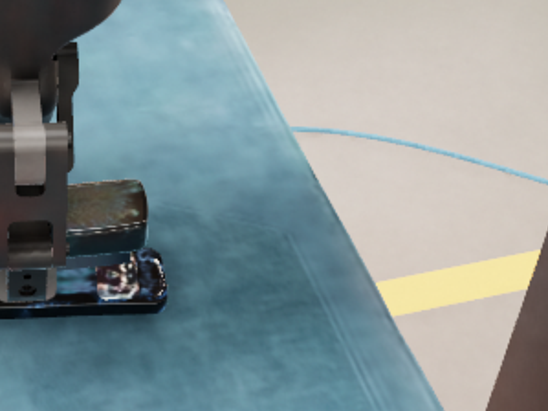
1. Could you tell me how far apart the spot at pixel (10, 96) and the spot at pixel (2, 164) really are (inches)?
1.1 inches
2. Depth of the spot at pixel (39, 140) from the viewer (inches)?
20.1 inches
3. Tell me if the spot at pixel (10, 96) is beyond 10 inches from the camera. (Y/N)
Y
